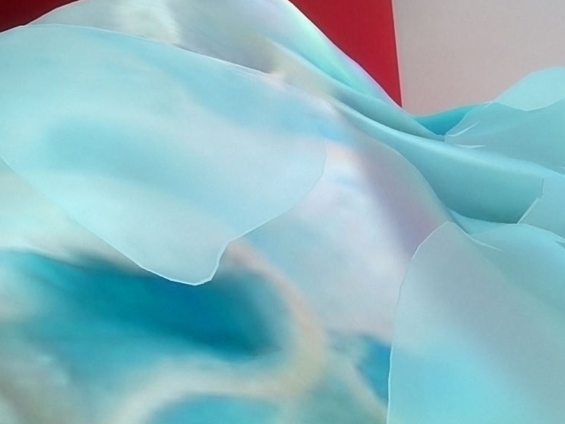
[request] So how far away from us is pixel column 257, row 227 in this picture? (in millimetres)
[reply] 86 mm.
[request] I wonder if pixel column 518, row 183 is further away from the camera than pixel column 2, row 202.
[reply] Yep.
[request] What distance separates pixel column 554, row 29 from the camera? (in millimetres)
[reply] 330 mm.
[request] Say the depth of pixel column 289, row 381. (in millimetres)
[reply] 90 mm.
